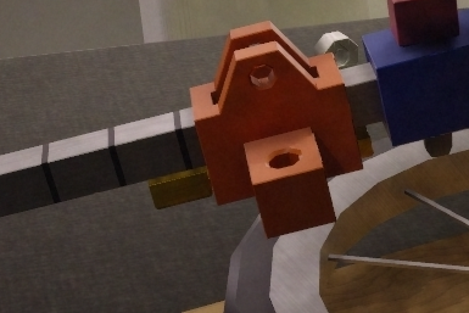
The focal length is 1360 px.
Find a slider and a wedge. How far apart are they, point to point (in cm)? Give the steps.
Slider: pixel (288, 116), depth ≈ 38.7 cm
Wedge: pixel (420, 6), depth ≈ 38.2 cm
Gap across the image ≈ 4.9 cm
Depth gap = 38.7 − 38.2 = 0.5 cm
Distance = √(gap across the image² + depth gap²) = √(4.9² + 0.5²) = 4.9 cm
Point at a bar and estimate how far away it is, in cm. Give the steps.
Position in the image: (154, 138)
Edge pixels: (53, 142), (68, 200)
Span in pixels = √((68 − 53)² + (200 − 142)²) = 60 px
Physical span ≈ 1.8 cm
Depth = focal length × physical span / span in pixels = 1360 × 1.8 / 60 = 40.8 cm
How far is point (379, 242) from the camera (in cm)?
58.1
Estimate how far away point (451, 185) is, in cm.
53.9
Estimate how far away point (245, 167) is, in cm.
39.2
